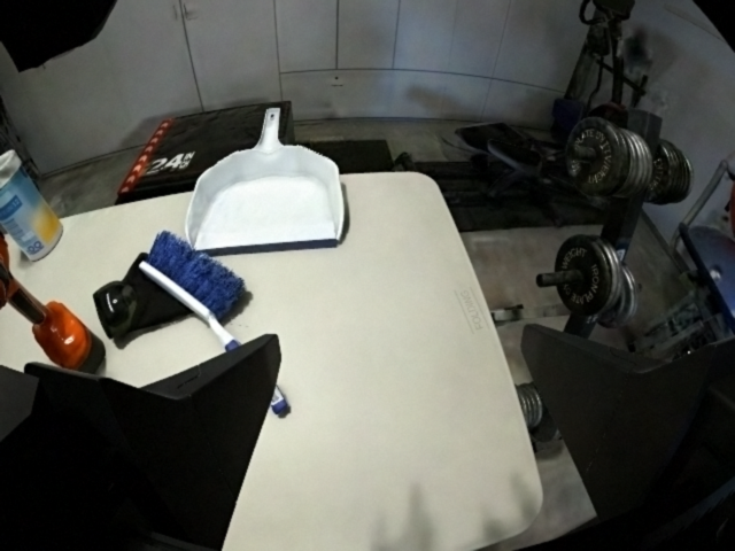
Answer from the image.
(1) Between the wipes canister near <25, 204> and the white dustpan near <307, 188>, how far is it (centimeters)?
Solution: ~55.9 cm
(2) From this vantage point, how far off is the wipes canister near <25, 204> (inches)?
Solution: ~14.2 in
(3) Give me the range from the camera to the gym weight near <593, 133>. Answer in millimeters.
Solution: ~405 mm
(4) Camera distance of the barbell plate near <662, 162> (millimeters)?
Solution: ~403 mm
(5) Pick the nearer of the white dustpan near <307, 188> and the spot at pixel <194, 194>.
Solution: The spot at pixel <194, 194>
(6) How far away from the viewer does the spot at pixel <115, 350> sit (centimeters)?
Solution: ~35.7 cm
